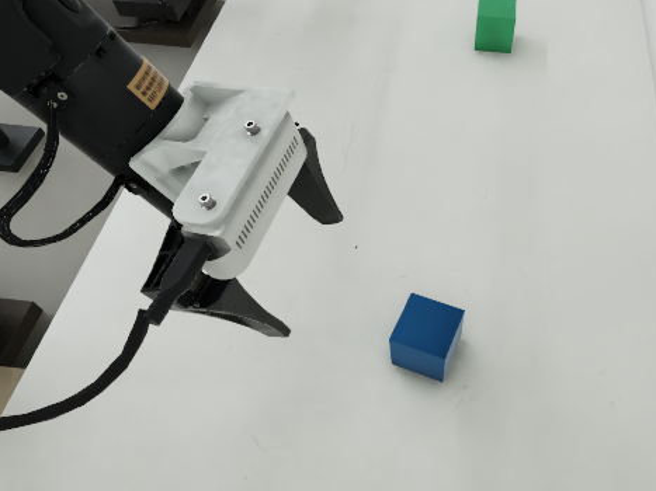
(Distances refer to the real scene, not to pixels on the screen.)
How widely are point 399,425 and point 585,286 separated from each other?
23.0 centimetres

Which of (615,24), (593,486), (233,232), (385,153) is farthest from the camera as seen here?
(615,24)

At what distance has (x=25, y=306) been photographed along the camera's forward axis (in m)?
0.615

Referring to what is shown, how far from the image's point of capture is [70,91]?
28.6 centimetres

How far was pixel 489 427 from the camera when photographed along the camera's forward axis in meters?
0.444

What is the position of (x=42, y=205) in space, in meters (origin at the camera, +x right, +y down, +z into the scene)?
(-0.316, -0.042, 0.723)

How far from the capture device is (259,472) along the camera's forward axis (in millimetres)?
455

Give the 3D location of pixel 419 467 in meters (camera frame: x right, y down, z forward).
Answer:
(0.076, 0.182, 0.434)

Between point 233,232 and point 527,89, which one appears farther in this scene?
point 527,89

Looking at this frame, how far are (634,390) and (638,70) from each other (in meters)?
0.462

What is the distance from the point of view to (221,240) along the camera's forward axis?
25.0 cm

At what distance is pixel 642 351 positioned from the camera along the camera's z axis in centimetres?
46.1

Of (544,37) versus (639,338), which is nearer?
(639,338)

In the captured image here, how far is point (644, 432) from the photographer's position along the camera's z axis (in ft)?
1.371

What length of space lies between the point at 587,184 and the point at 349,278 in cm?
29.0

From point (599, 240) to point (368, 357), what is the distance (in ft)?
0.889

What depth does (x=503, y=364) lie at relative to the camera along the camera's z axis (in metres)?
0.476
